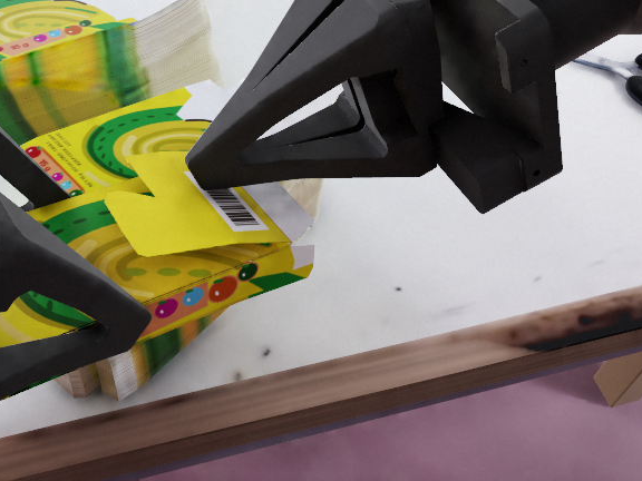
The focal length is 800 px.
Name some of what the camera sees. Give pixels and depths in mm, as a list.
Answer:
- black handled scissors (635, 85): 610 mm

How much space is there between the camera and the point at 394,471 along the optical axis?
43.04 inches

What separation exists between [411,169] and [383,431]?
907 mm

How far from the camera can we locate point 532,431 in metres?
1.150

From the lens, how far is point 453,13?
9.91 inches

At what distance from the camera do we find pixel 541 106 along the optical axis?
0.751 feet

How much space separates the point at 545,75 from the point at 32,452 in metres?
0.293

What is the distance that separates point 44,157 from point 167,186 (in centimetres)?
15.5

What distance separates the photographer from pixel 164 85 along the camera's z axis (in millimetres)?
514

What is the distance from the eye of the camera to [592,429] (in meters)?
1.161

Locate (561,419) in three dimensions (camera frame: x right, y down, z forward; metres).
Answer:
(0.343, 0.256, 1.166)

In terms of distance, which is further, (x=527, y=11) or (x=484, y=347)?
(x=484, y=347)

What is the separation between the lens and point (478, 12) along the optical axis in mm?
233

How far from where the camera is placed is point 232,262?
0.816 ft

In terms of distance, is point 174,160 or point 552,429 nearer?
point 174,160

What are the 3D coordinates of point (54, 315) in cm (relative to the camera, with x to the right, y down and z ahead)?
(-7.6, 2.2, 22.6)

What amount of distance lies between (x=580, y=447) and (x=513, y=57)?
3.407 feet

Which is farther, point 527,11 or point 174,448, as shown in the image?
point 174,448
